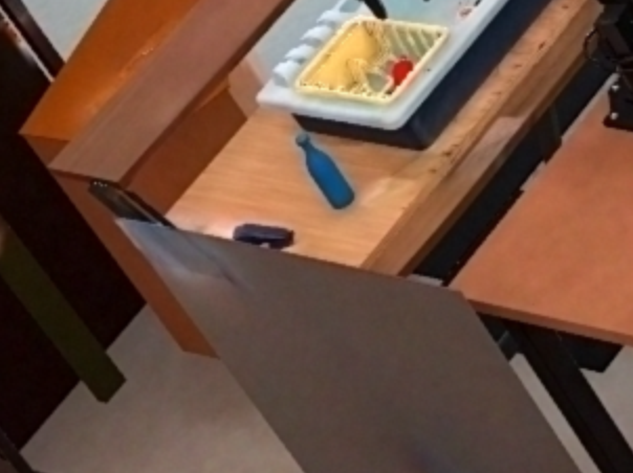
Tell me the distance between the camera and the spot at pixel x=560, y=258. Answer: 11.8 ft
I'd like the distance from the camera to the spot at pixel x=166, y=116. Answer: 13.3 ft
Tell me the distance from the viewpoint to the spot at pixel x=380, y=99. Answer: 12.5 ft
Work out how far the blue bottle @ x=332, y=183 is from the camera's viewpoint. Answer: 12.5 ft
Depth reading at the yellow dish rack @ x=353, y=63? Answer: 12.9 ft
